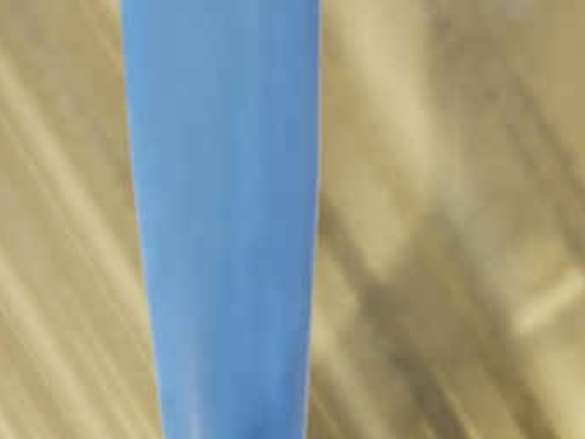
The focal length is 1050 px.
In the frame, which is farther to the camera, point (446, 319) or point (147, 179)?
point (446, 319)

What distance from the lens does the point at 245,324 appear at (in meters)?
0.068

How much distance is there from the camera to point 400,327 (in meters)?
0.099

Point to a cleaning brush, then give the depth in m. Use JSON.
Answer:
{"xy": [195, 62], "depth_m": 0.062}

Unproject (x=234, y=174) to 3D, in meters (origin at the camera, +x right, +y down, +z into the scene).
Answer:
(-0.004, -0.003, 0.064)

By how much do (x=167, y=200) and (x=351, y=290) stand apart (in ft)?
0.121

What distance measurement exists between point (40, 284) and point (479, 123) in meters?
0.068

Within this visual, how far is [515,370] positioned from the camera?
0.091m

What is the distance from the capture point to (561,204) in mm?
83

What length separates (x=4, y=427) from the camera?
15.2 centimetres

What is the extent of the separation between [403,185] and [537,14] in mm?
19

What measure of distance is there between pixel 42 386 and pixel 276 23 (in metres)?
0.096

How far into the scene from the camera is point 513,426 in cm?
9.5

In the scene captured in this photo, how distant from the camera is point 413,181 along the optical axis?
9.0cm

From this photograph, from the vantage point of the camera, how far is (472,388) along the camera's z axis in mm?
96

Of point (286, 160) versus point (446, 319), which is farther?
point (446, 319)

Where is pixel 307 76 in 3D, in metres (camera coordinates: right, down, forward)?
(0.001, -0.008, 0.062)
